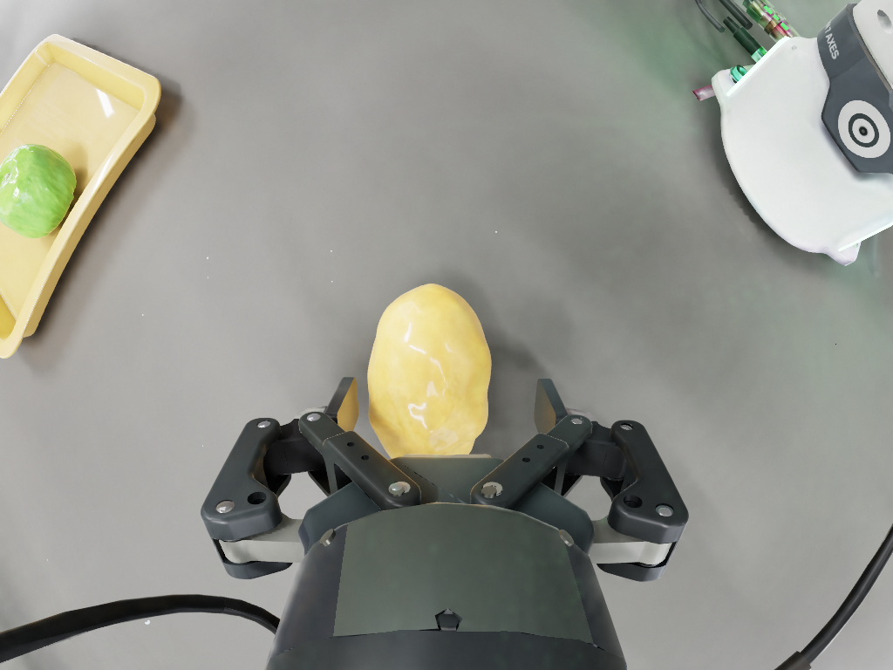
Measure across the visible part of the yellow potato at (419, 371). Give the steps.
Physical span ≈ 5.5 cm
Opposite edges: (368, 371), (490, 371)
Span in pixels = 490 − 368 = 122 px
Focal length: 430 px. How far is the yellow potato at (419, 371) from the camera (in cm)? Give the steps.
Distance = focal length × physical span ÷ span in pixels = 430 × 5.5 ÷ 122 = 19.4 cm
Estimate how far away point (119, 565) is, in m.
0.23
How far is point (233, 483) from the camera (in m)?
0.11
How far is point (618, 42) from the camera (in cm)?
28.0
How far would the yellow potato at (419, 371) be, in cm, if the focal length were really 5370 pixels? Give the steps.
Distance = focal length × physical span ÷ span in pixels = 5370 × 5.5 ÷ 122 = 242.1 cm
